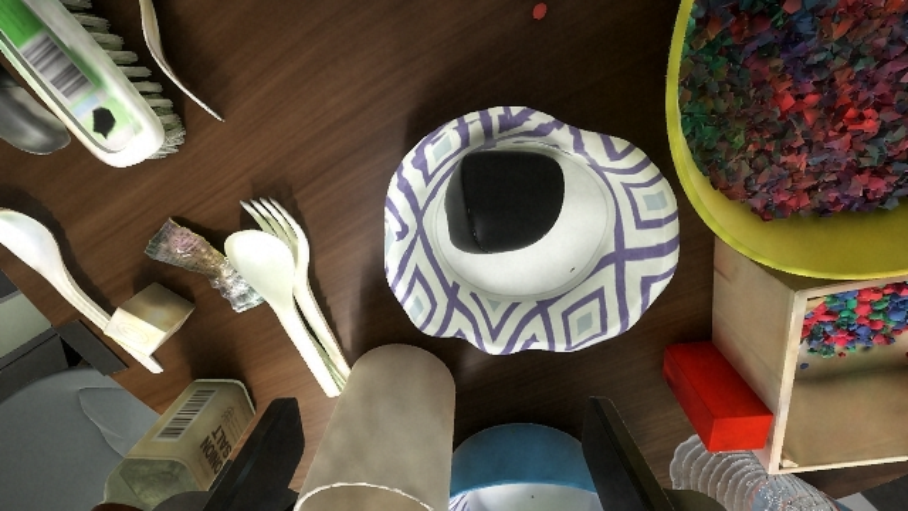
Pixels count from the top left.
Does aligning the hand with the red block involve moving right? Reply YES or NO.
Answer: YES
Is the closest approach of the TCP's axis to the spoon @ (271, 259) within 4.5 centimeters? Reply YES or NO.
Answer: NO
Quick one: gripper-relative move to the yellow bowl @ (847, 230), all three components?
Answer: right: 17.3 centimeters; up: 4.1 centimeters; forward: 5.1 centimeters
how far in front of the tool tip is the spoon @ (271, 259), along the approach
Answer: 11.3 centimeters
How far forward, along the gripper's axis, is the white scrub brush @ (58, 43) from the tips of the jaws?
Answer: 8.2 centimeters
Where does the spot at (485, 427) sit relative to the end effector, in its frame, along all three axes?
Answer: right: 3.0 centimeters; down: 15.2 centimeters; forward: 12.9 centimeters
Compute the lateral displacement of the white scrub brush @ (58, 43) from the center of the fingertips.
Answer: left: 16.8 centimeters
